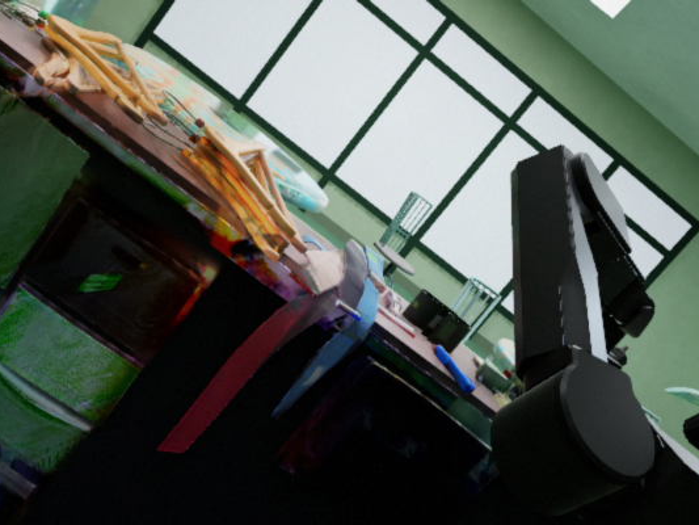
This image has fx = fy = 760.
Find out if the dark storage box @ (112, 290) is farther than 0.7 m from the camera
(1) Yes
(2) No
(1) Yes
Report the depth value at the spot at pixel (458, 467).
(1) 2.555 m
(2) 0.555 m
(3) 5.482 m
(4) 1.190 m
(4) 1.190 m
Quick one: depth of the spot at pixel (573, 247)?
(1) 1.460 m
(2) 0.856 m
(2) 0.856 m
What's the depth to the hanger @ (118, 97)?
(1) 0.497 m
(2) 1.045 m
(2) 1.045 m
